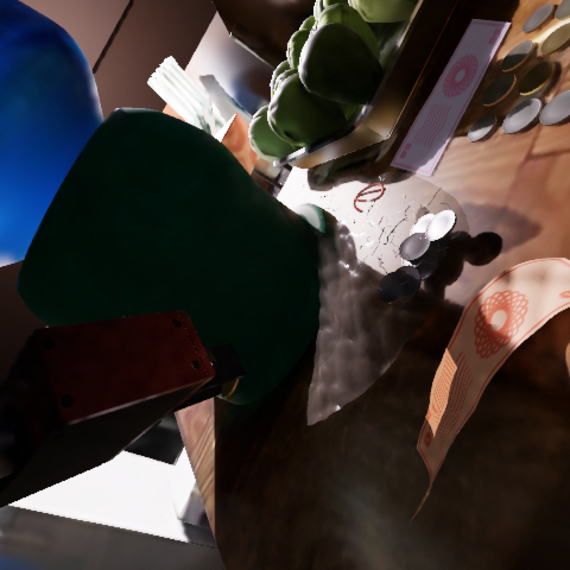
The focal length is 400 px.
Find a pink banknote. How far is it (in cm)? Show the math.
Pixel: (434, 132)
Opposite edges: (410, 170), (492, 20)
Size in pixels = √((492 - 410)² + (170 - 20)²) = 171 px
Real size ≈ 15.9 cm
Distance from the camera = focal length · real size / size in pixels = 400 · 15.9 / 171 = 37.2 cm
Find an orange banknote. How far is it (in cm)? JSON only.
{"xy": [464, 359], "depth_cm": 21.8}
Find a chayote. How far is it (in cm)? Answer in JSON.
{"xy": [335, 55], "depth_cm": 40.2}
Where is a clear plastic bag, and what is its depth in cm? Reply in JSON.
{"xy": [390, 226], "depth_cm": 29.8}
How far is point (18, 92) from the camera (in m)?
0.288
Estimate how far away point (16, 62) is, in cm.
28.7
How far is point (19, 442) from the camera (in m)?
0.191
